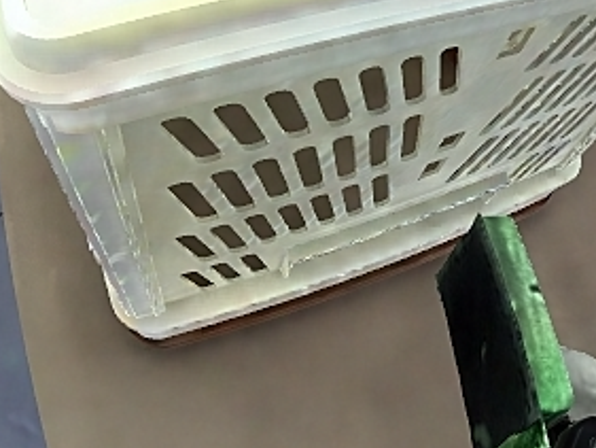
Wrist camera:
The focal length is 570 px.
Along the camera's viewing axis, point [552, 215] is 326 millimetres out.
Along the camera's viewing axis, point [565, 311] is 303 millimetres out.
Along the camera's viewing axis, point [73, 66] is 80 millimetres out.
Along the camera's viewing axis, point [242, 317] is 264 millimetres out.
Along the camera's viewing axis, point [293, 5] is 88 millimetres out.
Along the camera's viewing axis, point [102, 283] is 270 millimetres out.
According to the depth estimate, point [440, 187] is 230 millimetres from the camera.
